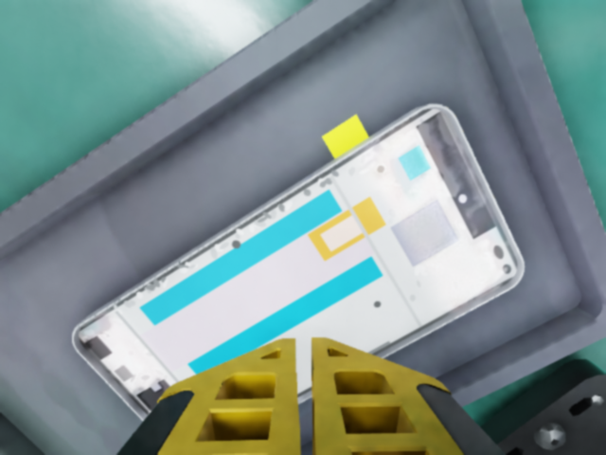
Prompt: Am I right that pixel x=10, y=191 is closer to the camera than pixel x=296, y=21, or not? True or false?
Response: false

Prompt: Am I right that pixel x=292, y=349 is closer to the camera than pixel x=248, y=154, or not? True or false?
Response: true

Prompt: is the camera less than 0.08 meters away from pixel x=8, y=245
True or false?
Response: false

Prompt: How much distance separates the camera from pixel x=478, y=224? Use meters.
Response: 0.118 meters

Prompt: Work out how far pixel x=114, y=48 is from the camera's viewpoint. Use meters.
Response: 0.109 meters

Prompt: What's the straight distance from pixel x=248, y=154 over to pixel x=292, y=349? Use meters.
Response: 0.068 meters

